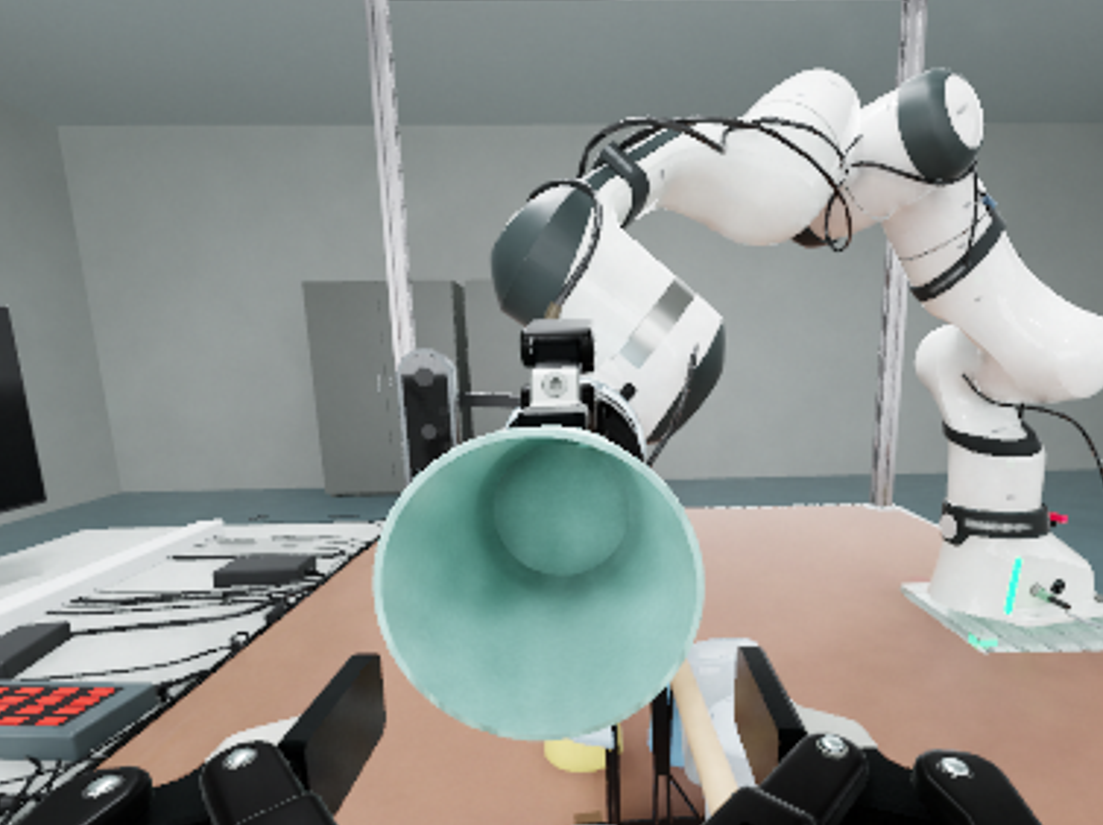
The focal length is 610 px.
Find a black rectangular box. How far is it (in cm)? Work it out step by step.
Pixel: (282, 566)
Edges: (211, 573), (304, 569)
Apparent size = sqrt((304 - 211)^2 + (573 - 569)^2) = 93 px
Real size: about 15.1 cm
Distance from the camera = focal length * real size / apparent size = 610 * 15.1 / 93 = 99.0 cm
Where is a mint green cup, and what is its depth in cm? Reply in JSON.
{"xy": [507, 539], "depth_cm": 21.2}
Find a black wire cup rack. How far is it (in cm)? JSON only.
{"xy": [686, 700], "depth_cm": 31.6}
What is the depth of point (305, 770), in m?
0.112
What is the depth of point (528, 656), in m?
0.171
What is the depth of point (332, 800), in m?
0.122
